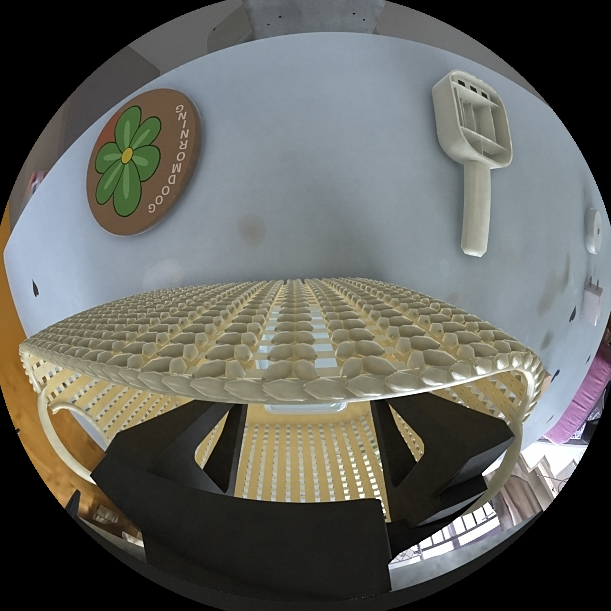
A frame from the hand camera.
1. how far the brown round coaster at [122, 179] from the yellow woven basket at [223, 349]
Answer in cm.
Around 13.4 cm.
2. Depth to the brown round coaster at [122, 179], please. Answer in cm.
It's roughly 8.0 cm from the lens.
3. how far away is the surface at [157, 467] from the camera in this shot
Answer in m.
Its depth is about 0.033 m.
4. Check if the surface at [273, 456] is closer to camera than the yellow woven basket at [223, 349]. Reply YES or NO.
NO
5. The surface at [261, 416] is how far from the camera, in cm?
Its depth is about 15.2 cm.
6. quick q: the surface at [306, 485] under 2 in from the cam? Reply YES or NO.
NO
